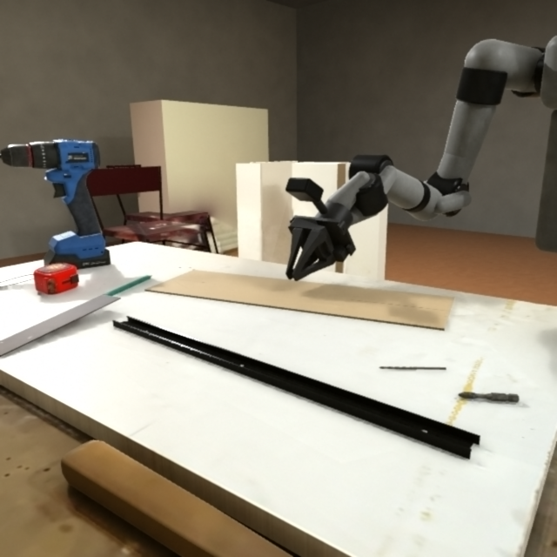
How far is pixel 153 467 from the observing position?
0.359 metres

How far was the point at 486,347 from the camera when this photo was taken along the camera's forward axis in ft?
1.731

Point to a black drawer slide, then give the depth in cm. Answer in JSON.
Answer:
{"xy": [271, 375], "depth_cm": 46.4}

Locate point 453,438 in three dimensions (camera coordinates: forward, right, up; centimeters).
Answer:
(36.2, 13.3, -12.1)

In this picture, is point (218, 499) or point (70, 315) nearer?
point (218, 499)

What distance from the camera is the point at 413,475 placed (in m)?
0.324

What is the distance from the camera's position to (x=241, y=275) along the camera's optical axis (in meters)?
0.835

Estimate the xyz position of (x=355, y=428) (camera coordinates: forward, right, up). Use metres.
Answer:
(0.379, 0.061, -0.119)

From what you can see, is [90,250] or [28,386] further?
[90,250]

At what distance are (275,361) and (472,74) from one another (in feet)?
2.437

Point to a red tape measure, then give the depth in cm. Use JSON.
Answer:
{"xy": [66, 274], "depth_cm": 75.9}

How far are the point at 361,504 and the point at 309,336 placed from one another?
279mm

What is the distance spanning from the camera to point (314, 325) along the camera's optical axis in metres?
0.600

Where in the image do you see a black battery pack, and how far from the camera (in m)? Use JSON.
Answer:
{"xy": [50, 255], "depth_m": 0.900}

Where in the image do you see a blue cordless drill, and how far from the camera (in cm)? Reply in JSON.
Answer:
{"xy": [75, 171], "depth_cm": 88.5}

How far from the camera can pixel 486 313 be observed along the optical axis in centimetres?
63.5

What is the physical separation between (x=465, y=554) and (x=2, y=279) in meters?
0.841

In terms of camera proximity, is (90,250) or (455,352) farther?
(90,250)

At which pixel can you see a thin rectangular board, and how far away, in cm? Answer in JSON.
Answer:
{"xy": [300, 300], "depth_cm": 69.1}

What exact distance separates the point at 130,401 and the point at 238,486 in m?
0.155

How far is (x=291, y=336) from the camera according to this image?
22.35 inches

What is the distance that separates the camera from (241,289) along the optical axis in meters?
0.751
